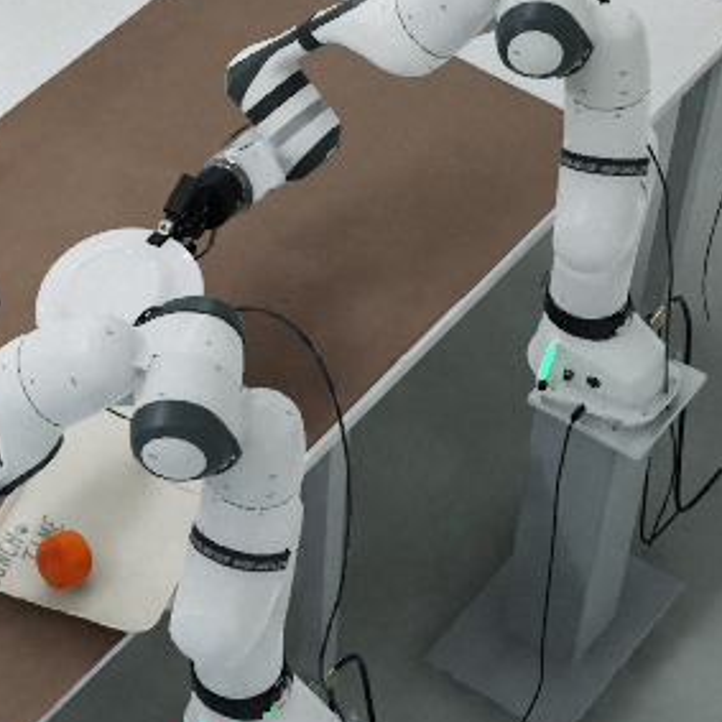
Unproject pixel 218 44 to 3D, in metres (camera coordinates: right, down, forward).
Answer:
(-0.231, -0.509, 3.588)

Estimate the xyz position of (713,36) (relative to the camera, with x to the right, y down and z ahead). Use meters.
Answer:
(0.564, -0.520, 3.645)

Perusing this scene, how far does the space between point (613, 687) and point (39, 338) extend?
1.645 metres

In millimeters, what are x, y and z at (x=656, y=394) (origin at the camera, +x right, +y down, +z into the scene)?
(427, 49, 3243)

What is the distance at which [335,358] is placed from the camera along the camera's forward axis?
10.286 ft

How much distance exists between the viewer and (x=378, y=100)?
350.9 cm

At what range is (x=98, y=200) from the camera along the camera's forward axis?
3.335 m

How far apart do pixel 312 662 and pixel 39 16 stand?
3.773ft

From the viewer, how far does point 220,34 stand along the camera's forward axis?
11.829ft

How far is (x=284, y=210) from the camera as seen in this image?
3.334 metres

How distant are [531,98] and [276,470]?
51.47 inches

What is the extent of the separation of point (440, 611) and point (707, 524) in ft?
1.692

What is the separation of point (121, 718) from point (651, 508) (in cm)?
102.2

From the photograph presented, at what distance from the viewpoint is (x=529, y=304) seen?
4.271m

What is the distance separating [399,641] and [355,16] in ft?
4.064

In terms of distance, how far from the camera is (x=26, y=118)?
345.2cm

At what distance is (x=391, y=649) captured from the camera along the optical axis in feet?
12.185

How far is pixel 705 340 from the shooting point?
166.34 inches
